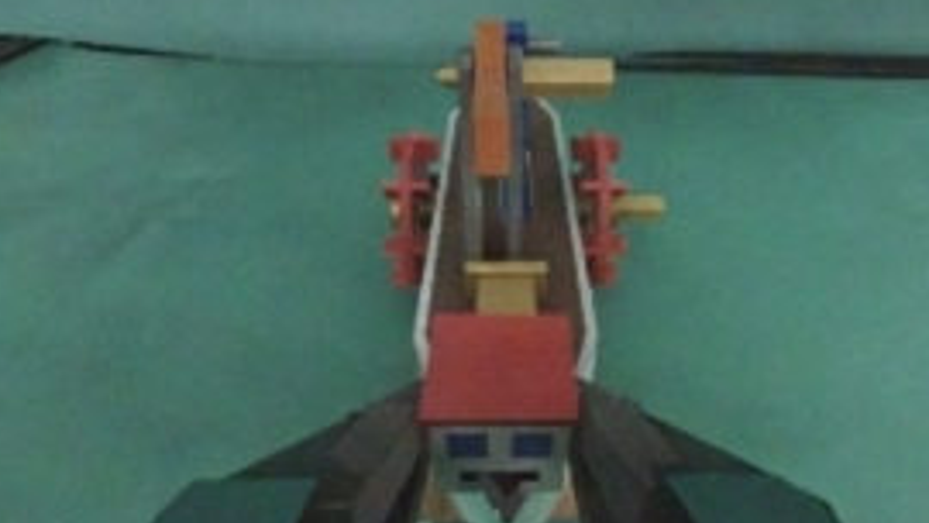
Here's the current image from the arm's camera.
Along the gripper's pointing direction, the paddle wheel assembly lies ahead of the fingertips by 9 cm.
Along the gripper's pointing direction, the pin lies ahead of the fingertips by 5 cm.
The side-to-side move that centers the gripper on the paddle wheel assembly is 4 cm right.
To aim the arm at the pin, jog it 1 cm right and 7 cm up.
